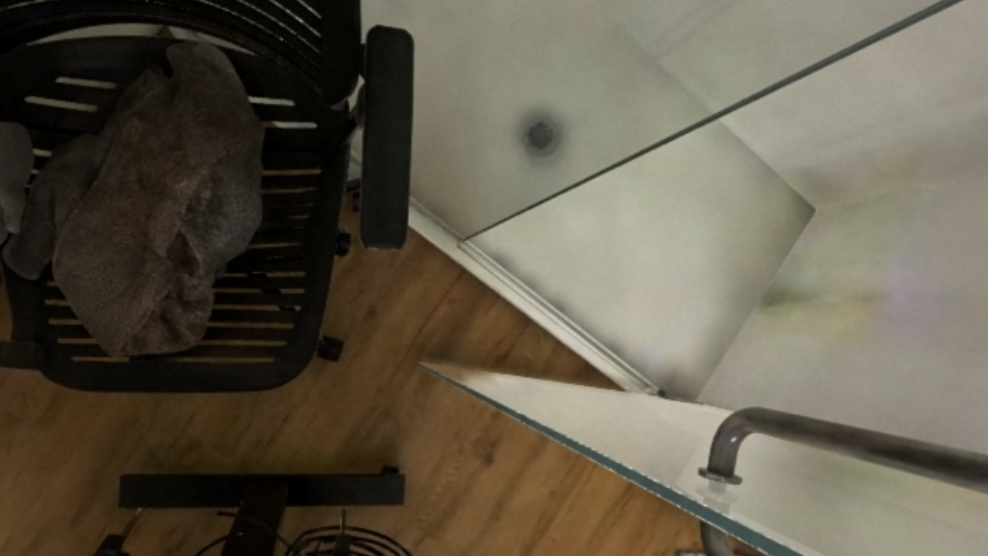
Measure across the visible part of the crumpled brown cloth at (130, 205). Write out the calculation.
Physical size ≈ 30.2 cm
Edges: (124, 115), (141, 353)
Apparent size = sqrt((141 - 124)^2 + (353 - 115)^2) = 239 px
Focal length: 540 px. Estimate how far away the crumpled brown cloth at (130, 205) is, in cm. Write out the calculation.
Depth = focal length * physical size / apparent size = 540 * 30.2 / 239 = 68.2 cm
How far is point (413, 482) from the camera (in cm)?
133.7
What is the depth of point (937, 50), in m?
0.995
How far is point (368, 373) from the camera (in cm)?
130.3
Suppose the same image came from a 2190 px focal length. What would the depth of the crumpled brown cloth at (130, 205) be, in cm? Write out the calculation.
Depth = focal length * physical size / apparent size = 2190 * 30.2 / 239 = 276.7 cm
